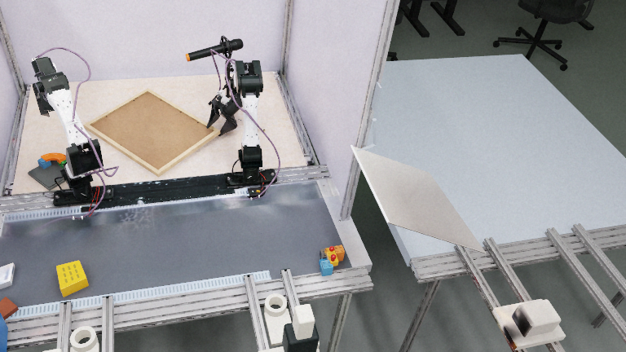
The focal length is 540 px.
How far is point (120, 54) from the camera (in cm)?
245.3
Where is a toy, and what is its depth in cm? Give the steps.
Position in the image: (332, 255)
Endpoints: (318, 262), (343, 259)
Size in the image = sqrt((343 - 318)^2 + (262 - 259)^2) = 25 px
True size: about 8.9 cm
Distance = focal length * true size / size in the image = 540 * 8.9 / 25 = 192.2 cm
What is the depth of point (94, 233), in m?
1.825
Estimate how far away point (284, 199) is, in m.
2.037
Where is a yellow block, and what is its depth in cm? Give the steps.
Position in the image: (68, 286)
Endpoints: (66, 263), (76, 291)
Size in the image = sqrt((76 - 66)^2 + (291 - 263)^2) = 30 px
True size: about 9.6 cm
Distance = focal length * true size / size in the image = 540 * 9.6 / 30 = 172.8 cm
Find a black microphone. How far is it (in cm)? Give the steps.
Position in the image: (206, 54)
Endpoints: (186, 58), (222, 48)
Size in the image = sqrt((222 - 186)^2 + (58 - 48)^2) = 37 px
True size: about 15.7 cm
Distance = focal length * true size / size in the image = 540 * 15.7 / 37 = 229.1 cm
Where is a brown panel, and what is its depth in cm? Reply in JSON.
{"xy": [131, 123], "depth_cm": 224.6}
